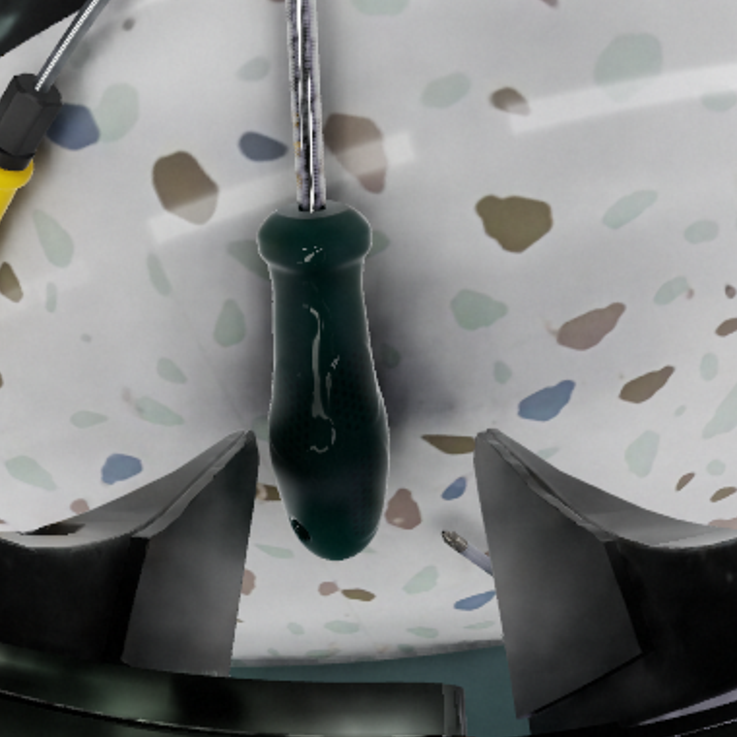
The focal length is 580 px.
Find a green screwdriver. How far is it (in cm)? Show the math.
Location: (338, 388)
Endpoints: (260, 228), (366, 219)
Span in the image = sqrt((366 - 260)^2 + (228 - 219)^2) = 106 px
Physical span ≈ 2.2 cm
Depth = focal length * physical span / span in the image = 580 * 2.2 / 106 = 12.0 cm
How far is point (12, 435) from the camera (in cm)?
16.7
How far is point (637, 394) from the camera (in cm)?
16.1
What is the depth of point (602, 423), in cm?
16.6
